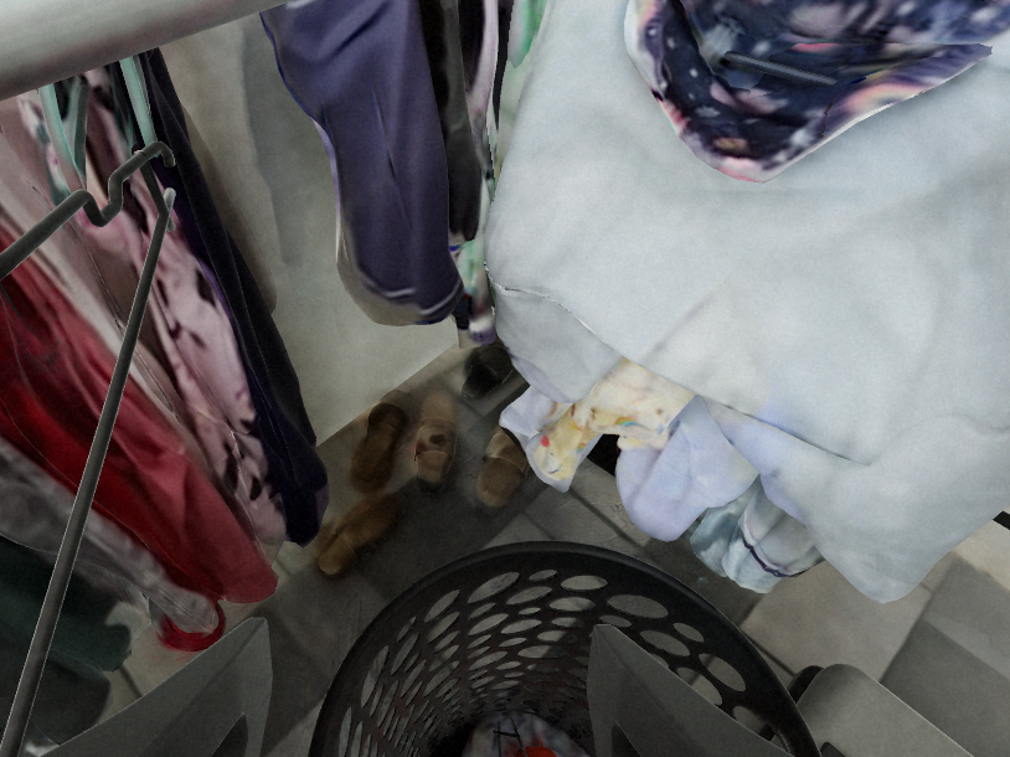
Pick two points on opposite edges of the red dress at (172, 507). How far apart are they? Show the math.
Physical span ≈ 7.7 cm
Opposite edges: (145, 545), (199, 471)
Span in the image = √((199 − 145)² + (545 − 471)²) = 92 px
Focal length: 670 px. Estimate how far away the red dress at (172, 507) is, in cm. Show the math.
Distance = focal length × physical span / span in the image = 670 × 7.7 / 92 = 56.1 cm
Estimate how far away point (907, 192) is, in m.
0.344
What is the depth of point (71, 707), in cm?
63.3
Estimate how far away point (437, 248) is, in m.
0.492
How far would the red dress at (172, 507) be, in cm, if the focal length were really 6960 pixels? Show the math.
Distance = focal length × physical span / span in the image = 6960 × 7.7 / 92 = 582.5 cm
